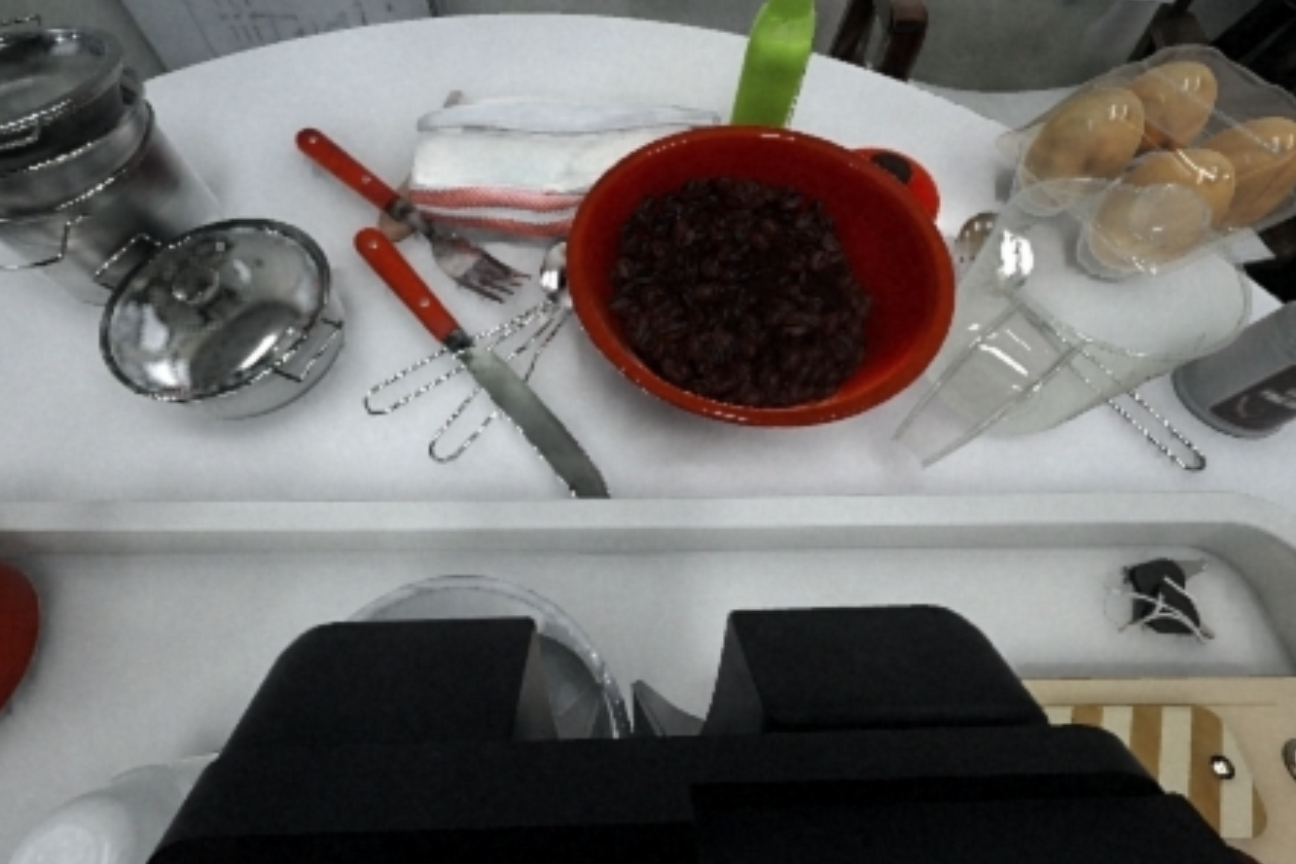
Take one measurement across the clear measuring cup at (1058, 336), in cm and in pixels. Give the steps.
Physical size ≈ 8.3 cm
Endpoints: (1000, 210), (1092, 408)
Size in the image = √((1092 - 1000)² + (408 - 210)²) = 218 px
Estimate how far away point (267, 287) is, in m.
0.257
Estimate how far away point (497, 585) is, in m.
0.144
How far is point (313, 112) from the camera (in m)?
0.391
